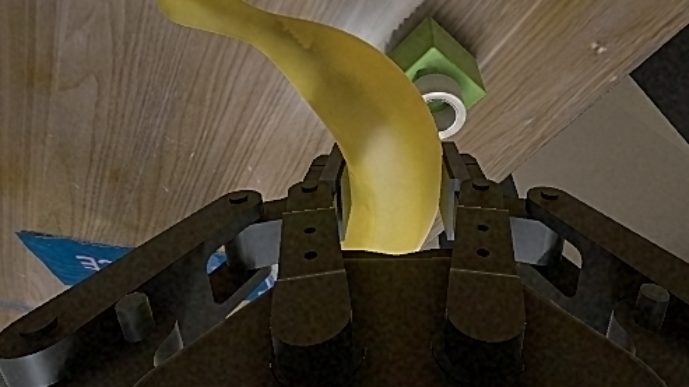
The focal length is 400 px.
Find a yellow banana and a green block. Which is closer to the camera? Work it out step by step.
Yellow banana: at (400, 159), depth: about 12.4 cm
Green block: at (422, 56), depth: about 26.5 cm
Comparison: 12.4 < 26.5
Closer: yellow banana
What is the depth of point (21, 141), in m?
0.371
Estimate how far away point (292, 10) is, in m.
0.294
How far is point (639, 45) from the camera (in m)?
0.318
